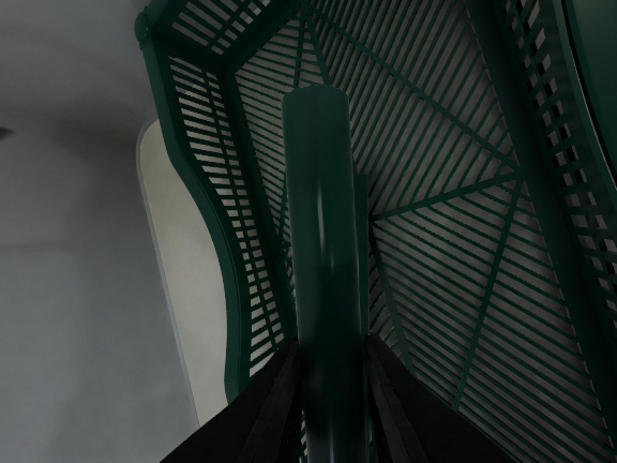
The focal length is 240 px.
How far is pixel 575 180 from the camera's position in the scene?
3.69 inches

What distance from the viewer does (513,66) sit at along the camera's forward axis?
116 millimetres

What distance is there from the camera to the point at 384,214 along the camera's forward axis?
0.162 metres

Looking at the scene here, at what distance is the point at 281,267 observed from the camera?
0.719 feet

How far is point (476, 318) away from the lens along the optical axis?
0.137 meters

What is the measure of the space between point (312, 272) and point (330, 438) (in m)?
0.050

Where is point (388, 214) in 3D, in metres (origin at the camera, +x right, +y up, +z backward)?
(0.055, 0.011, -0.160)

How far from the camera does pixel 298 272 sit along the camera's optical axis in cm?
7.1

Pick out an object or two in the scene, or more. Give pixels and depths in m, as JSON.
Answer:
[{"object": "green pole", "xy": [327, 183], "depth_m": 0.065}]

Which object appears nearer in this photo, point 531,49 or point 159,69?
point 531,49

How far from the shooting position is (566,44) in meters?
0.079

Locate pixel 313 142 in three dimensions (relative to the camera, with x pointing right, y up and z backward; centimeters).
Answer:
(0.2, 2.3, -6.4)

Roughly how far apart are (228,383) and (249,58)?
271 millimetres

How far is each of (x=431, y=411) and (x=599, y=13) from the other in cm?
12.9

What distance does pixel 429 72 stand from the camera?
0.139 meters

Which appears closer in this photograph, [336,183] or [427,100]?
[336,183]

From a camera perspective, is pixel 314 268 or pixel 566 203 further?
pixel 566 203

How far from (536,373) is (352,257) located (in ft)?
0.458
